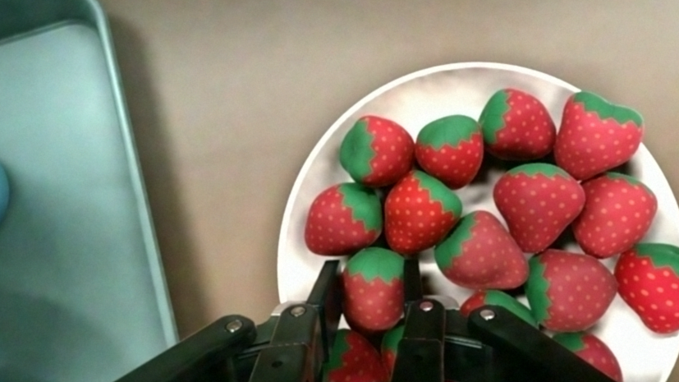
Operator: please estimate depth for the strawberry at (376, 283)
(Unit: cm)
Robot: 14.3 centimeters
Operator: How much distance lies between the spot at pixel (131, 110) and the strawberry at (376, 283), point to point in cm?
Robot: 16.4 centimeters
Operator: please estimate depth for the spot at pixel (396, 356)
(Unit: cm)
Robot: 8.9 centimeters
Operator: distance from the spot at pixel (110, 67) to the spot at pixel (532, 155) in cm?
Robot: 20.6 centimeters
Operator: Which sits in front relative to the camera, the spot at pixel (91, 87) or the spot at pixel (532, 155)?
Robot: The spot at pixel (532, 155)
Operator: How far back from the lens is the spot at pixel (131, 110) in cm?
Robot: 21.4 centimeters
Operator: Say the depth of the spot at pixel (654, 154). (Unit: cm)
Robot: 16.0 centimeters
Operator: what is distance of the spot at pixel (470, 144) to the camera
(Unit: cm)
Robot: 14.5 centimeters
